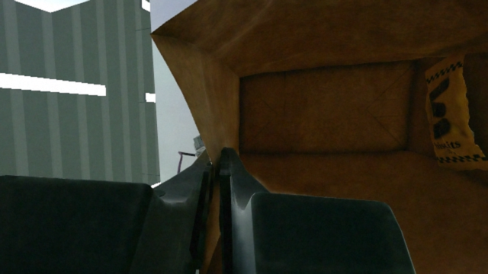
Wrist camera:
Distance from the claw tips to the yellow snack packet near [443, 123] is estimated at 0.237 m.
